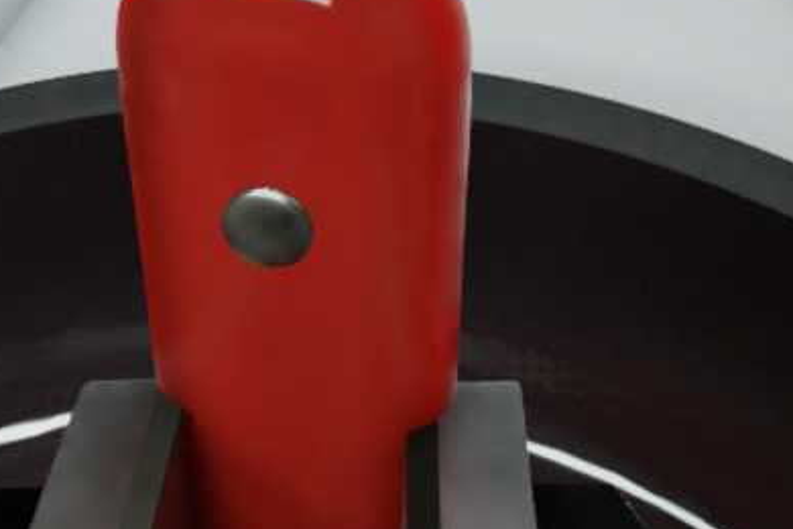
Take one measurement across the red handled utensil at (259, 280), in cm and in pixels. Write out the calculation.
Actual size ≈ 1.8 cm
Edge pixels: (144, 280), (461, 280)
Size in pixels = 461 - 144 = 317 px
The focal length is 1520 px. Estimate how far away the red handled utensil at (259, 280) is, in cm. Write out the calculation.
Distance from the camera = focal length · actual size / size in pixels = 1520 · 1.8 / 317 = 8.6 cm
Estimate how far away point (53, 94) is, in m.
0.218
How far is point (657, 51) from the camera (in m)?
0.279
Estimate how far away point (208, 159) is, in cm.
7.8
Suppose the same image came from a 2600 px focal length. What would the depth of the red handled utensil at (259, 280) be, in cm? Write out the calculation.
Distance from the camera = focal length · actual size / size in pixels = 2600 · 1.8 / 317 = 14.8 cm
